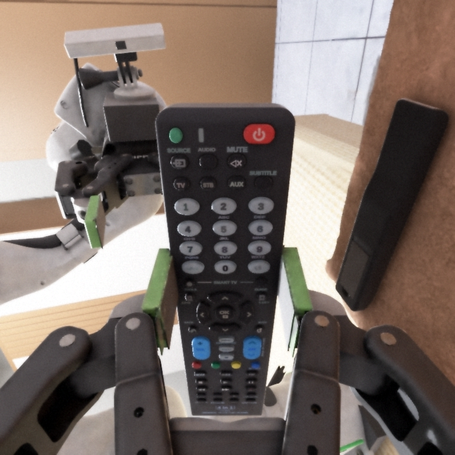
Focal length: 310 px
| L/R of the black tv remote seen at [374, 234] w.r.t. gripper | right |
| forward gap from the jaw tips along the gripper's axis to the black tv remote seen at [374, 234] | 136 mm |
